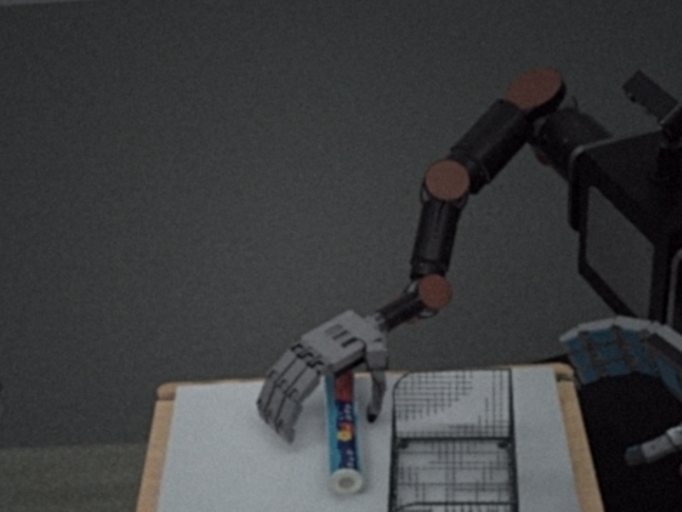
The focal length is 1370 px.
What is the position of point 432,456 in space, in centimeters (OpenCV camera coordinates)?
(16.1, 35.4, 241.3)

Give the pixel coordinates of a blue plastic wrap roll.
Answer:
(343,454)

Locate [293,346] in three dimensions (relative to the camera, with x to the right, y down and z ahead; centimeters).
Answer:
(-8.4, 16.3, 244.9)

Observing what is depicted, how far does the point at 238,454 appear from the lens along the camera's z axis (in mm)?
2451

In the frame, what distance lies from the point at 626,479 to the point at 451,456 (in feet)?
1.425

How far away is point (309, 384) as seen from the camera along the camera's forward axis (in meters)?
2.388

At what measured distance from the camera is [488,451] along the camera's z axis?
7.924 feet

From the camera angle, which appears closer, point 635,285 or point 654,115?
point 654,115

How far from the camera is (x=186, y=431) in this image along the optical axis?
2511 mm

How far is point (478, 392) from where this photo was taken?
254.5cm

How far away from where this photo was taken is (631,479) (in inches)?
104.13

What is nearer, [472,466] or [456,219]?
[472,466]

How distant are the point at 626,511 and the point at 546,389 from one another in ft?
0.924

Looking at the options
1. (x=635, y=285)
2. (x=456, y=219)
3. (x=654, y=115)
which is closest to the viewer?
(x=654, y=115)

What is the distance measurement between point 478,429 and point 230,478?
451 millimetres

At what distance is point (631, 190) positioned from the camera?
242.3cm

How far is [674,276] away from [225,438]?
2.767ft

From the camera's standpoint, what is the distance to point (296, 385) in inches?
94.47
